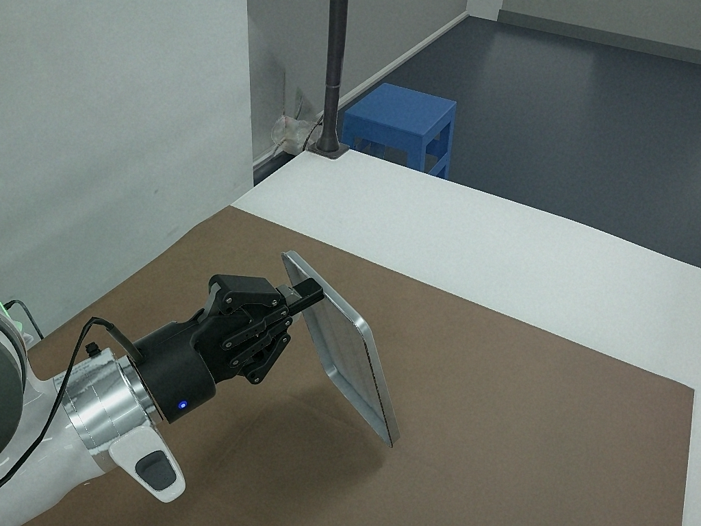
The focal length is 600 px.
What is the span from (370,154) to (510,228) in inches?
57.83

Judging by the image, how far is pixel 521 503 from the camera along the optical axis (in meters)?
0.672

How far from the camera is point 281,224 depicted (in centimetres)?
106.0

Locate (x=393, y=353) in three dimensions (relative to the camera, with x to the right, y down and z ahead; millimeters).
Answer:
(60, 126, 835)

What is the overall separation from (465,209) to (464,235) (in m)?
0.085

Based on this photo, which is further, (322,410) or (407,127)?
(407,127)

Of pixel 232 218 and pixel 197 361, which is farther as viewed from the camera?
pixel 232 218

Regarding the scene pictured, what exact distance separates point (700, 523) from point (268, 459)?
1.633ft

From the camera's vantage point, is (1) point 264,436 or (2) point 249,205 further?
(2) point 249,205

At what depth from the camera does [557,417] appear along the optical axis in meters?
0.770

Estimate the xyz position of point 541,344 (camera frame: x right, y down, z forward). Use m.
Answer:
(0.278, 0.118, 0.868)

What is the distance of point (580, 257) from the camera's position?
103.7 centimetres

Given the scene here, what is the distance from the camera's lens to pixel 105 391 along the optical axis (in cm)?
44.9

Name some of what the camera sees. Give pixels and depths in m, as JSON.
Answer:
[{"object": "blue stool", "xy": [401, 107], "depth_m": 2.150}, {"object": "silver tray", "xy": [350, 365], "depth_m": 0.676}]

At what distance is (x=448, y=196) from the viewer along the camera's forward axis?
1163 mm

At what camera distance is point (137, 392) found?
466 mm

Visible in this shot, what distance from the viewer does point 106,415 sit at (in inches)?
17.51

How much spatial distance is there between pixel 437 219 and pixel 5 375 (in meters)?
0.844
